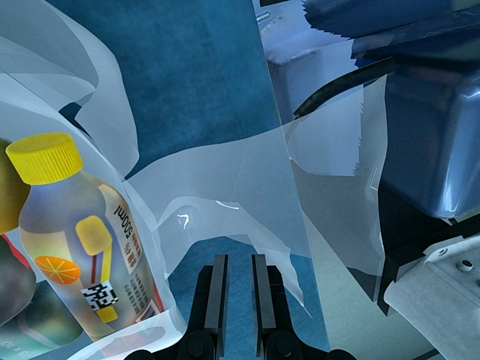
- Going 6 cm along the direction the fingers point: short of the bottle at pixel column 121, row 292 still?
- no
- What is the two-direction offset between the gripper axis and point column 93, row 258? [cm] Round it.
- left by 9 cm; down by 1 cm
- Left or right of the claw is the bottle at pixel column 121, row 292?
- left
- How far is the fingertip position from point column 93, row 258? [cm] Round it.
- 9 cm
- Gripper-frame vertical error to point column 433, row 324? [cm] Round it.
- down by 24 cm
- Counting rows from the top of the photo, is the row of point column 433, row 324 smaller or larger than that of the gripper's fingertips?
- larger
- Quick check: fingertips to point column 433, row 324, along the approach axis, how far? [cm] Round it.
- 11 cm
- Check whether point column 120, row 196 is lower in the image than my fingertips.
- no
